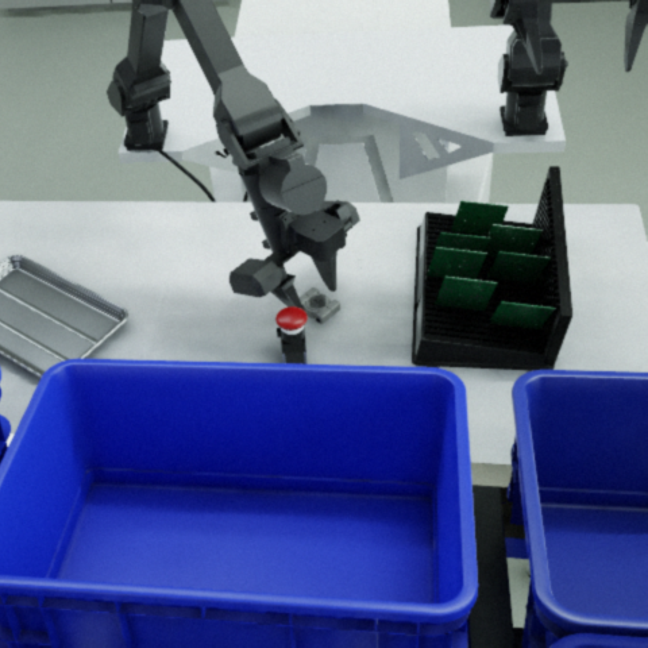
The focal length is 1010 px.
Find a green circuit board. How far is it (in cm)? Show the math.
Position in the image: (509, 265)
Edge pixels: (492, 264), (542, 270)
Size in the image = √((542 - 492)² + (270 - 264)²) = 50 px
Physical size ≈ 5.9 cm
Distance from the camera = focal length × physical size / size in the image = 1010 × 5.9 / 50 = 119.2 cm
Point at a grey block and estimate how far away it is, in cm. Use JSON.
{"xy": [326, 312], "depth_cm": 128.2}
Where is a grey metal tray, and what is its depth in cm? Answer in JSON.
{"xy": [50, 330], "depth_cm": 133.6}
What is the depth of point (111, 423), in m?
1.07
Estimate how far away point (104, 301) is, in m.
1.35
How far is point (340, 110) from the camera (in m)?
1.78
